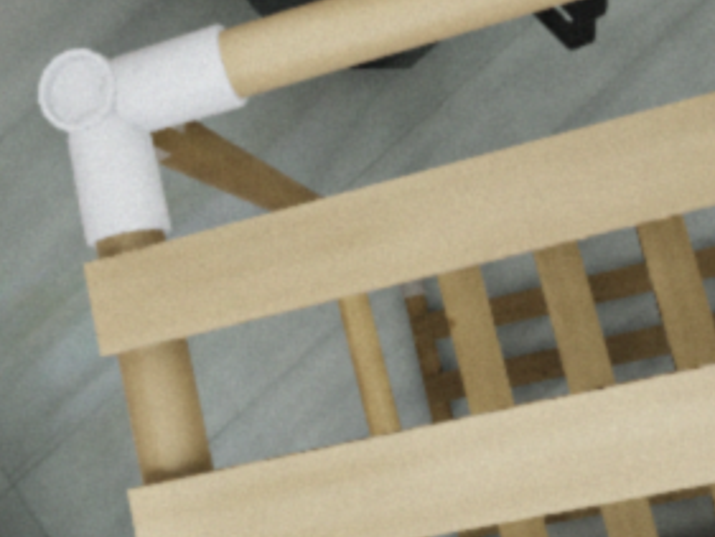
between the surface at (x=125, y=143) and the surface at (x=525, y=309) which is further from camera
the surface at (x=525, y=309)
How far are the surface at (x=125, y=143) and the wooden slat shelf rack at (x=540, y=189) from each other in cm?
10.2 cm
Now determine: the surface at (x=421, y=334) or the wooden slat shelf rack at (x=540, y=189), which is farther from the camera?
the surface at (x=421, y=334)
Depth of the surface at (x=291, y=26) from the viewer in cm?
21.6 cm
